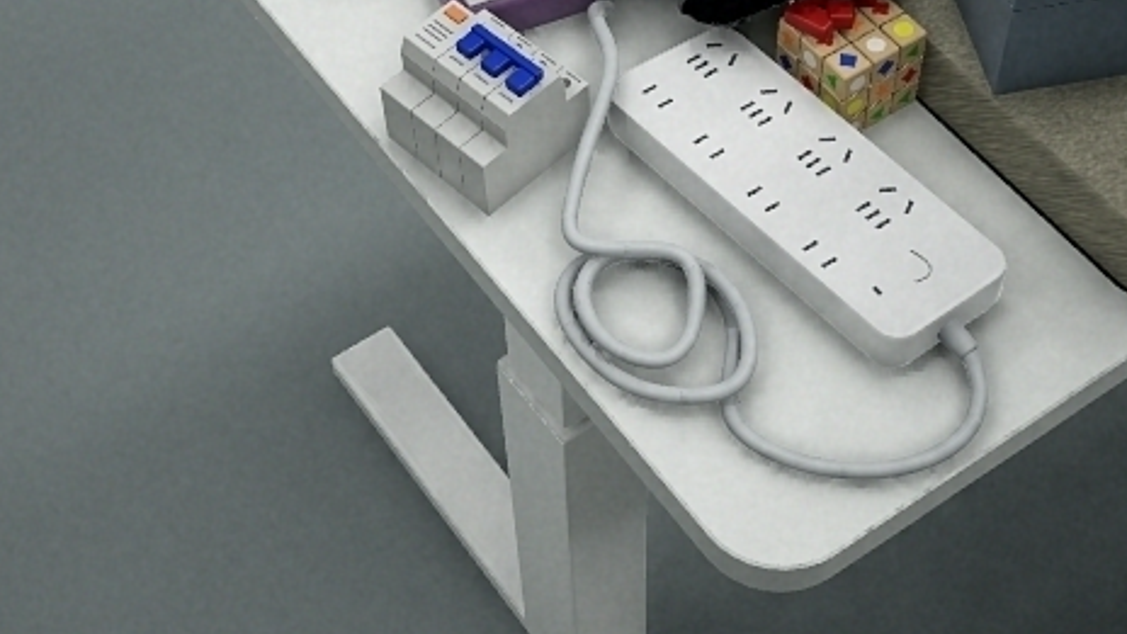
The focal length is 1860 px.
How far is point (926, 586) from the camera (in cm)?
159.9
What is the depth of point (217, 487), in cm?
170.9
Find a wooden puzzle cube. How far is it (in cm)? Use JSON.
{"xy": [892, 54], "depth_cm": 93.3}
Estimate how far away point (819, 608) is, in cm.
159.5
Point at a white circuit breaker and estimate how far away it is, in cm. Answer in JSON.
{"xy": [452, 78], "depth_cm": 93.5}
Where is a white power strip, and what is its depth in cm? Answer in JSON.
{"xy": [708, 142], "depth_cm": 93.7}
